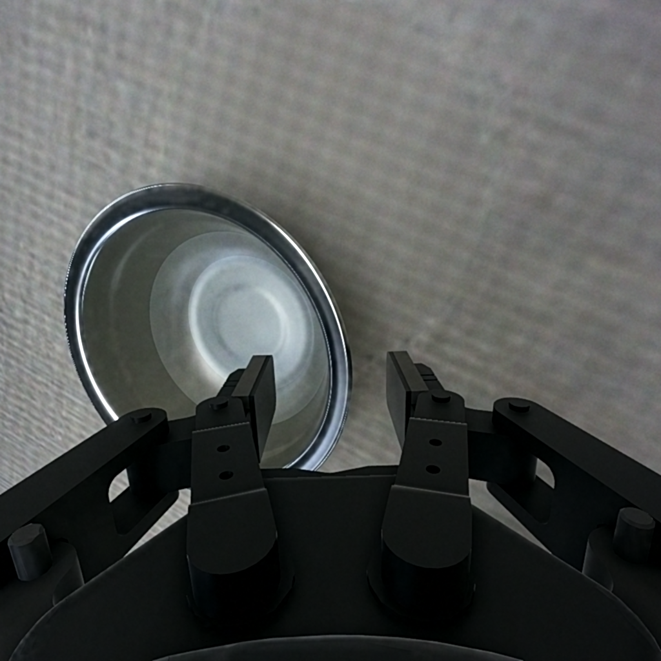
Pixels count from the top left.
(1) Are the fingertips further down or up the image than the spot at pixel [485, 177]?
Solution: Down
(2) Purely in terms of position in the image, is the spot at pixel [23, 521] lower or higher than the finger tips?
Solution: Lower
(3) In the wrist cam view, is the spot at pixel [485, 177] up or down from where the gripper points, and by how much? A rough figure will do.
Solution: 7 centimetres up
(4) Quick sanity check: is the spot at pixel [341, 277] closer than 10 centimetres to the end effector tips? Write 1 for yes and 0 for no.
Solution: 1
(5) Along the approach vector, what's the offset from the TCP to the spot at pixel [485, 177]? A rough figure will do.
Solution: About 3 centimetres
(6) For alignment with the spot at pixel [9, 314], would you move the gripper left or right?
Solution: Left
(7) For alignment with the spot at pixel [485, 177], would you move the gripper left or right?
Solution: Right
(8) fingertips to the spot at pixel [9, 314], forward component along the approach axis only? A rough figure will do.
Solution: About 13 centimetres
